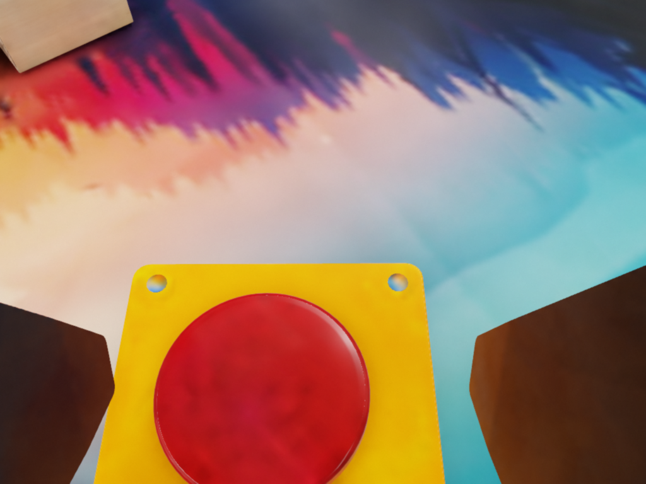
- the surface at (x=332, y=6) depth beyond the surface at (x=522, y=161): 56 mm
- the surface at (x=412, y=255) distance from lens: 226 mm
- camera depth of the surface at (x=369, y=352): 137 mm
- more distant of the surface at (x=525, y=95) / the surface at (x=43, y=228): The surface at (x=525, y=95)
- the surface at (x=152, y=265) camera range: 149 mm
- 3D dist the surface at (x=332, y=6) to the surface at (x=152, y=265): 205 mm
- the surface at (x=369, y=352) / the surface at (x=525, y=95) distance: 180 mm
